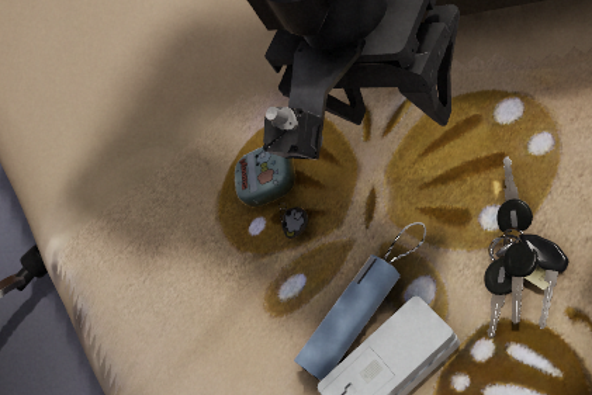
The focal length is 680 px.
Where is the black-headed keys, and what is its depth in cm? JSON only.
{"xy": [520, 264], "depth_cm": 52.5}
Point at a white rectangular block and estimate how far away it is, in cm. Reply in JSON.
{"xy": [371, 373], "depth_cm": 52.6}
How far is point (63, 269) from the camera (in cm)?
76.3
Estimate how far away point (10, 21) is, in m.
1.104
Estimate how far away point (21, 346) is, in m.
1.385
